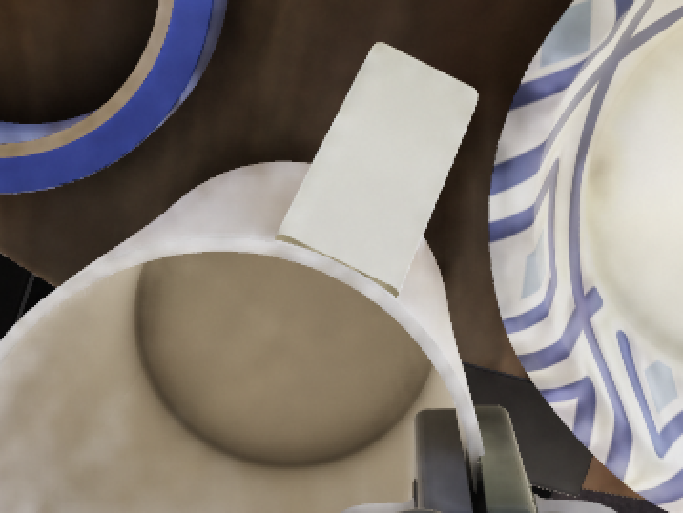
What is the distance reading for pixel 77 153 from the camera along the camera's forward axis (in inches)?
9.11

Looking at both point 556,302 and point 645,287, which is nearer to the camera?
point 556,302

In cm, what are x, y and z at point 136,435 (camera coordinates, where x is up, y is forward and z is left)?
(-3.9, 23.5, 4.5)

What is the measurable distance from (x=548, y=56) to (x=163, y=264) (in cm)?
10.1

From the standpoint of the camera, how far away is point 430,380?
9.68 inches

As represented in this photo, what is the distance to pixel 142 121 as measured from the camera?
0.229 metres

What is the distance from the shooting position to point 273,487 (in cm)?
24.8

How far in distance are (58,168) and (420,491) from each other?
12.7 cm

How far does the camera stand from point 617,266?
0.844ft

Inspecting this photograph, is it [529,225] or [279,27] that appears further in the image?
[279,27]

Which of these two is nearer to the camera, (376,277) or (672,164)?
(376,277)

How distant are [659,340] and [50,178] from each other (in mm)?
151

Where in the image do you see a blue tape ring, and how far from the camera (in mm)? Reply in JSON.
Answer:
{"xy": [79, 142], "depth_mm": 231}

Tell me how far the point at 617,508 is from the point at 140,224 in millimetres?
1341

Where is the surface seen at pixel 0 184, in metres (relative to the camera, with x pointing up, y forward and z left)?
(0.016, 0.234, 0.075)

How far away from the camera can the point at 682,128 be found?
0.247 meters

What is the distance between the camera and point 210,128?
25.3 cm

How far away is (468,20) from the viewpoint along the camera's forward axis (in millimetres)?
243
